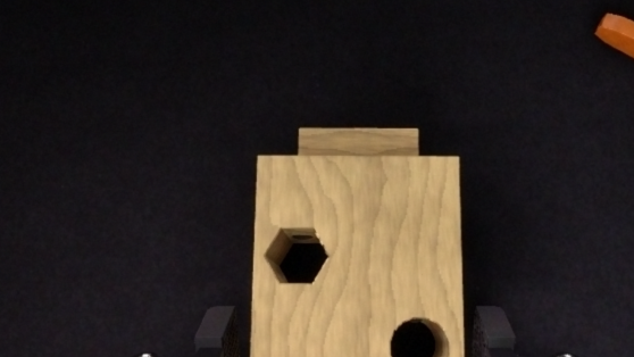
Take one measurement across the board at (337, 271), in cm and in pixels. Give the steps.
True size ~ 5.8 cm
Opposite edges: (253, 271), (462, 271)
Apparent size = 462 - 253 = 209 px
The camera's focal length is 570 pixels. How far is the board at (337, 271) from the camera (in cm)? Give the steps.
Depth = focal length * true size / apparent size = 570 * 5.8 / 209 = 15.8 cm
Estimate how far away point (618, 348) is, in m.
0.184
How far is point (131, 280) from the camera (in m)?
0.188
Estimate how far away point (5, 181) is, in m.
0.194
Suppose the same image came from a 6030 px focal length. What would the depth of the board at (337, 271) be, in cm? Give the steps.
Depth = focal length * true size / apparent size = 6030 * 5.8 / 209 = 167.3 cm
